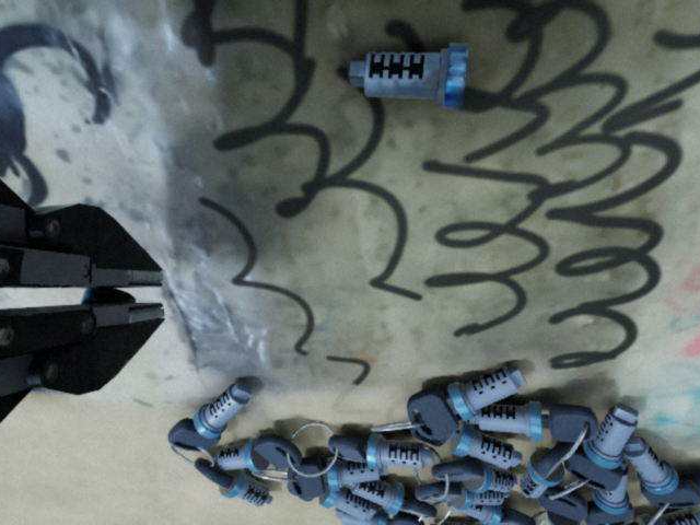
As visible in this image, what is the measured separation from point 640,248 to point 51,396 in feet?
0.965

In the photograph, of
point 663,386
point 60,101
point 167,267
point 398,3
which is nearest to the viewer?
point 398,3

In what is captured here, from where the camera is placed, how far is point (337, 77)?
142 mm

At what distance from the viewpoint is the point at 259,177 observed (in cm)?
16.3

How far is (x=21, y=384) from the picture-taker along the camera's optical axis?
102 mm

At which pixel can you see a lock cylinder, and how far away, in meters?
(403,74), 0.127 meters

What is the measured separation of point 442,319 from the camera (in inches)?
7.75

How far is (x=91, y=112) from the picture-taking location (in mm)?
153

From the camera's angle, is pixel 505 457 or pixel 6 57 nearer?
pixel 6 57

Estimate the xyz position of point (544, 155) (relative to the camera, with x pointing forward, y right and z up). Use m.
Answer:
(0.153, 0.065, 0.036)

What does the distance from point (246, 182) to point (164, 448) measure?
190mm

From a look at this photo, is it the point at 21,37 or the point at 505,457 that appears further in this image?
the point at 505,457

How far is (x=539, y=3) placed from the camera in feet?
0.419

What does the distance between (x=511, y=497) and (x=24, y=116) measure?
31.0cm

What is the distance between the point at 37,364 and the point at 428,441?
0.611ft

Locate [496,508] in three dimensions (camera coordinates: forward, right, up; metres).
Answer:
(0.261, 0.084, -0.142)

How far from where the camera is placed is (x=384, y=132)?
15.1 centimetres

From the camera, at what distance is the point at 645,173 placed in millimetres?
154
